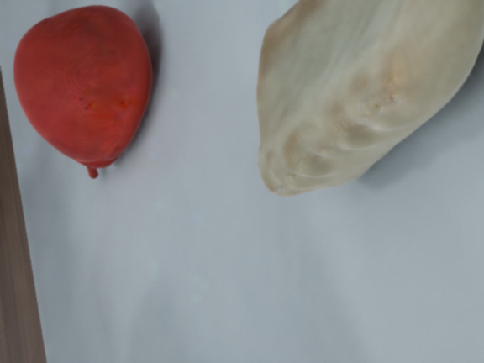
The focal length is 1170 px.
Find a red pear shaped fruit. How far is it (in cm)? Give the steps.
Pixel: (90, 75)
Opposite edges: (33, 25), (137, 129)
Size in pixels = √((137 − 33)² + (129 − 25)²) = 147 px
Actual size ≈ 7.7 cm
Distance = focal length × actual size / size in pixels = 1170 × 7.7 / 147 = 61.3 cm
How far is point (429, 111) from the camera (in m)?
0.335
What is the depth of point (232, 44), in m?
0.530
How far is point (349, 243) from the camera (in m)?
0.415
